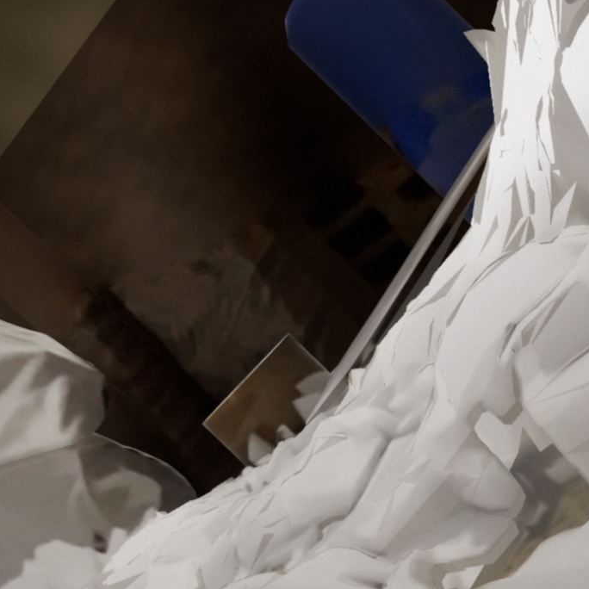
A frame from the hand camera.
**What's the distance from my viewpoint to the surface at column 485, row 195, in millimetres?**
977 millimetres.

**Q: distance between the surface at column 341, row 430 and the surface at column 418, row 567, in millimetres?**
492 millimetres.

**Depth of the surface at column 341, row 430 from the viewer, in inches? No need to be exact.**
44 inches.

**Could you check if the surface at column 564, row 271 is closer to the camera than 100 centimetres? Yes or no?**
Yes.

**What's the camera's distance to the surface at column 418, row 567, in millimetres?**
627 millimetres.

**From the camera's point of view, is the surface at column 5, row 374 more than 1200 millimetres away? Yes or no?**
Yes.

